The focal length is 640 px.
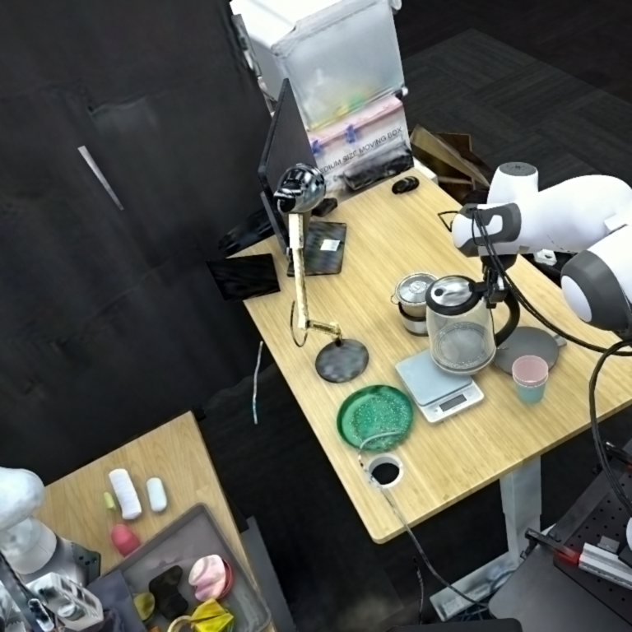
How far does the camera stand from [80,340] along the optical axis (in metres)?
2.286

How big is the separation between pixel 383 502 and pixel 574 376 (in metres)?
0.544

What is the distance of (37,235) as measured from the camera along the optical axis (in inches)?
78.44

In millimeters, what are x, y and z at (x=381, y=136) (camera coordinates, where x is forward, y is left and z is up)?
(2257, -230, 631)

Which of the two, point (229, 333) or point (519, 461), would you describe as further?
point (229, 333)

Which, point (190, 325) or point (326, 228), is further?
point (190, 325)

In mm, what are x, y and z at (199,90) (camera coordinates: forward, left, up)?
(1920, 348, 672)

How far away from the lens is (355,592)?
2.049 meters

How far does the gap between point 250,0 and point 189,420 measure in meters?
1.345

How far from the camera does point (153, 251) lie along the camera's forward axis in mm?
2188

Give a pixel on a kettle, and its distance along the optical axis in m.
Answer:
(457, 308), 1.420 m

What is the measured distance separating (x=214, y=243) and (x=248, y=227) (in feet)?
0.507

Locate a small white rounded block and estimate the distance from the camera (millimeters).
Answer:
(159, 496), 1663 millimeters

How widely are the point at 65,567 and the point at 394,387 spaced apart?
899 millimetres

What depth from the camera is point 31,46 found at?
66.45 inches

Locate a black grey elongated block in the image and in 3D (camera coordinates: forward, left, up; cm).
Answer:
[387, 165], at (226.7, -25.1, 53.0)

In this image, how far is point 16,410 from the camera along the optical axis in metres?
2.360

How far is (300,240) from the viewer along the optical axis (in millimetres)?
1462

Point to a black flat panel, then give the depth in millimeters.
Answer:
[263,280], 2016 millimeters

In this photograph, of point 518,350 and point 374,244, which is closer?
point 518,350

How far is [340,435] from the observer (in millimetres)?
1579
